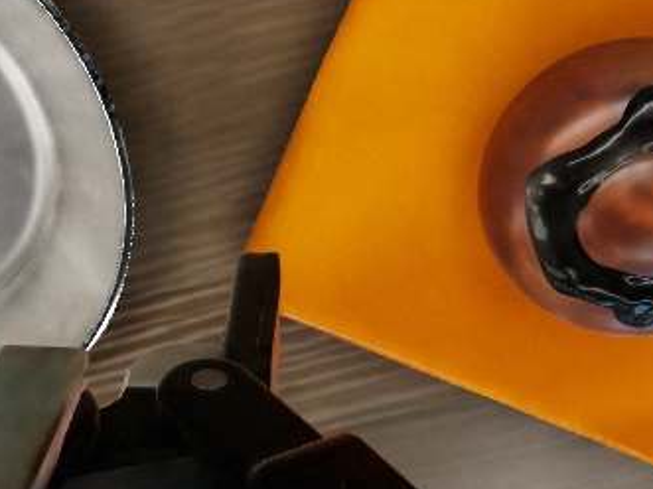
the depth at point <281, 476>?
Approx. 0.095 metres
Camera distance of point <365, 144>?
Approx. 0.218 metres
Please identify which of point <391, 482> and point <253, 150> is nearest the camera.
Point <391, 482>
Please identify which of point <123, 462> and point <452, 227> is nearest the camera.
Point <123, 462>
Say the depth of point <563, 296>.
Approx. 0.205 metres
